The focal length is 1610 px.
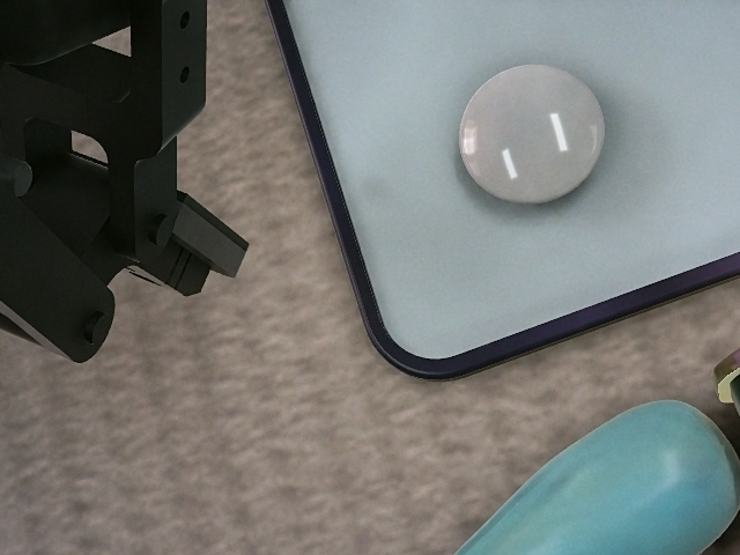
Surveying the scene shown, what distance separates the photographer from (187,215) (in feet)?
0.856

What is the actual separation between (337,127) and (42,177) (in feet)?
0.344

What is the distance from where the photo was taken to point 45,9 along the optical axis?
20.1 cm

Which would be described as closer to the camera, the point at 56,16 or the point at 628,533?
the point at 56,16

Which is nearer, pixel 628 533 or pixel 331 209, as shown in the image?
pixel 628 533

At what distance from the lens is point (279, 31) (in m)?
0.350

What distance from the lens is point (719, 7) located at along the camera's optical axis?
32.9cm

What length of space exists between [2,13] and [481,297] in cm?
15.1

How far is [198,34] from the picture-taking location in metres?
0.228

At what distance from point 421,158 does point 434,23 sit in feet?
0.099

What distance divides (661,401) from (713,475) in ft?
0.060

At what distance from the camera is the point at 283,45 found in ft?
1.144

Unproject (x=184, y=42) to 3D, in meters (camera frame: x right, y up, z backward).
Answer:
(-0.026, 0.033, -0.225)

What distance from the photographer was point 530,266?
326mm

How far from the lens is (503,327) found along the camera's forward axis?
325 mm

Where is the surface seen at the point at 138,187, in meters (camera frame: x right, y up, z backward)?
(-0.034, 0.013, -0.239)

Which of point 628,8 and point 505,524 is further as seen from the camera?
point 628,8

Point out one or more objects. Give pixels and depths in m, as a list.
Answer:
- glossy round disc (532,154): 0.320 m
